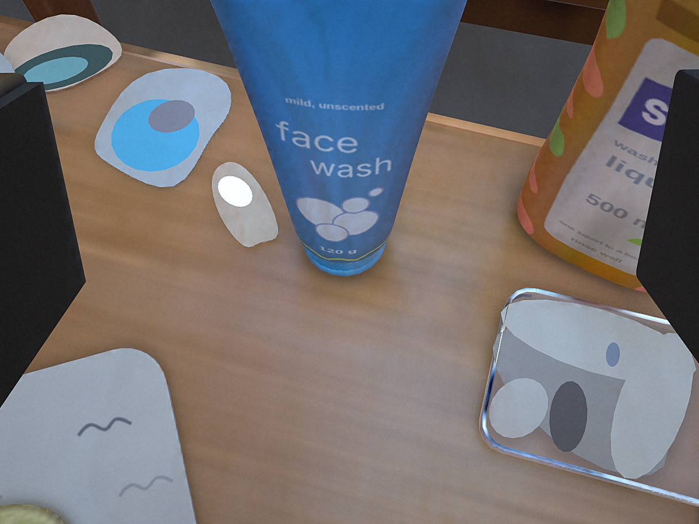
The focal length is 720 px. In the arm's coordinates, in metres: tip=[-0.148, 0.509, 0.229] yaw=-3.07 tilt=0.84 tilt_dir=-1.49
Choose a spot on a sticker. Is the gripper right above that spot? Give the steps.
Sticker: at (246, 209)
Going straight down, the gripper lands at: (364, 421)
Gap right in the picture ≈ -0.053 m
Gap up in the picture ≈ 0.096 m
Picture right, in the arm's axes = (cos(yaw), sin(yaw)) = (cos(-3.07), sin(-3.07)) = (-0.997, -0.072)
Picture up, in the arm's axes = (-sin(yaw), cos(yaw)) = (0.072, -0.997)
Move = gap right * picture right + gap up * picture up = -0.053 * (-0.997, -0.072) + 0.096 * (0.072, -0.997) = (0.060, -0.092) m
Target = tip + move = (-0.148, 0.509) + (0.060, -0.092) = (-0.088, 0.417) m
Distance to move = sqrt(0.060^2 + (-0.092)^2) = 0.110 m
Lined up (within 0.02 m)? 0.110 >= 0.02, so no
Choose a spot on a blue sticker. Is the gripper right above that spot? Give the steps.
Blue sticker: at (182, 126)
Going straight down, the gripper lands at: (364, 421)
Gap right in the picture ≈ -0.087 m
Gap up in the picture ≈ 0.141 m
Picture right, in the arm's axes = (cos(yaw), sin(yaw)) = (cos(-3.07), sin(-3.07)) = (-0.997, -0.072)
Picture up, in the arm's axes = (-sin(yaw), cos(yaw)) = (0.072, -0.997)
Move = gap right * picture right + gap up * picture up = -0.087 * (-0.997, -0.072) + 0.141 * (0.072, -0.997) = (0.097, -0.134) m
Target = tip + move = (-0.148, 0.509) + (0.097, -0.134) = (-0.051, 0.375) m
Distance to move = sqrt(0.097^2 + (-0.134)^2) = 0.165 m
Lined up (within 0.02 m)? 0.165 >= 0.02, so no
